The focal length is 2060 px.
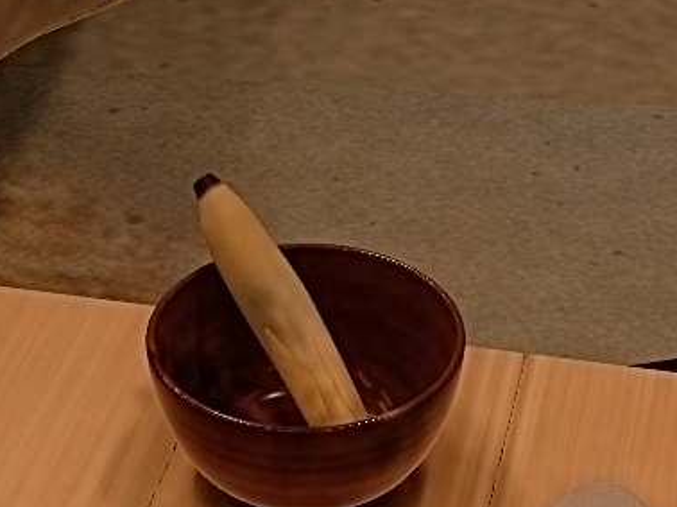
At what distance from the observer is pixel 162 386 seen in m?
0.89

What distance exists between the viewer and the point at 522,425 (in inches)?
38.66

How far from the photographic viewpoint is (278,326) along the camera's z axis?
931 millimetres

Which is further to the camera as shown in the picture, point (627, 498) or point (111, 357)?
point (111, 357)

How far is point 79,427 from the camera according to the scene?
38.65 inches

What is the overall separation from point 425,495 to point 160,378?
0.455 ft

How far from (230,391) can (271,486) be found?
100 mm

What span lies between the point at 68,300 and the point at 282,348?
177 mm

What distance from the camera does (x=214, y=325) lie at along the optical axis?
970mm

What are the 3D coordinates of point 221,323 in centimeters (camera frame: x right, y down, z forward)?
(-5.5, 3.3, 97.2)

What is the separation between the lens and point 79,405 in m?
0.99

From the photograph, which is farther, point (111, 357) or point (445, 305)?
point (111, 357)

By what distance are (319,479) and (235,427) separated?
44mm

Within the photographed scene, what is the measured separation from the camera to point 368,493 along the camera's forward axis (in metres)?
0.90

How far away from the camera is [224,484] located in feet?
2.96

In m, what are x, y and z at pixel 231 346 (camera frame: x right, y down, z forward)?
(-0.050, 0.044, 0.978)

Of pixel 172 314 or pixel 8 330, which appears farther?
pixel 8 330

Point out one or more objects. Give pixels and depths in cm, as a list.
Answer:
- banana (312, 368): 92.9 cm
